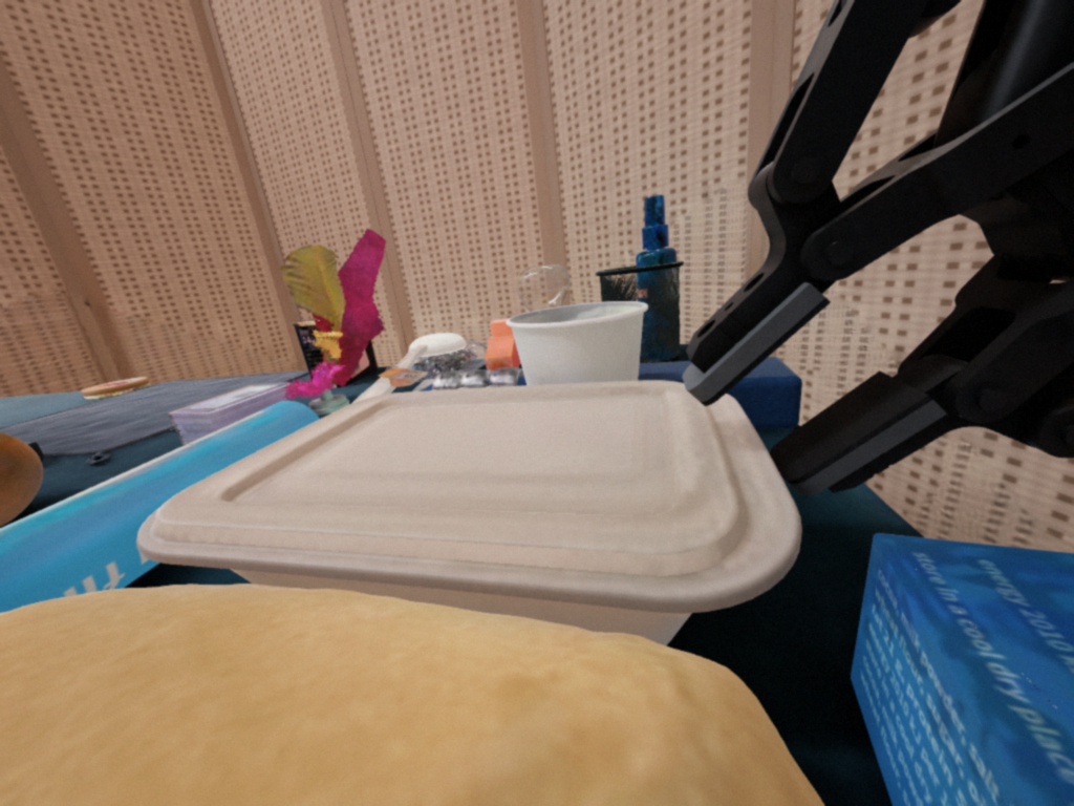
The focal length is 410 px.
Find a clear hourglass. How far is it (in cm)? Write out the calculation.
Location: (556, 281)
Edges: (517, 291), (570, 282)
Span in the image = √((570 - 517)² + (291 - 282)²) = 54 px
Physical span ≈ 5.3 cm
Depth = focal length × physical span / span in the image = 410 × 5.3 / 54 = 40.2 cm
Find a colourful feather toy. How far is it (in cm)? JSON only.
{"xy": [313, 281], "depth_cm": 33.4}
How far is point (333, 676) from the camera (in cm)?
5.9
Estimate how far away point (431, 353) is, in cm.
45.5
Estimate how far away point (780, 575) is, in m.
0.076
